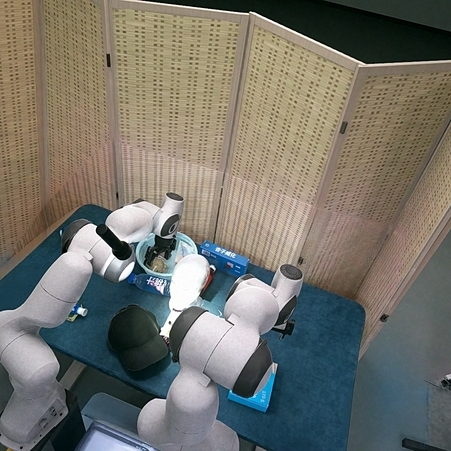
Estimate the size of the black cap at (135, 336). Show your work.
Actual span ≈ 23.2 cm
Edge pixels: (121, 308), (150, 365)
Span in the image = √((150 - 121)² + (365 - 308)²) = 64 px
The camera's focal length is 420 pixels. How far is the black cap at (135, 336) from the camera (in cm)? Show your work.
Depth = focal length · actual span / span in the image = 420 · 23.2 / 64 = 152.2 cm
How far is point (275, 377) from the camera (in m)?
1.53
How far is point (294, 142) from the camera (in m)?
1.59
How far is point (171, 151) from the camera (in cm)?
182.7
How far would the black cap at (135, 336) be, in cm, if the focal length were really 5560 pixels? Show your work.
Depth = focal length · actual span / span in the image = 5560 · 23.2 / 64 = 2015.5 cm
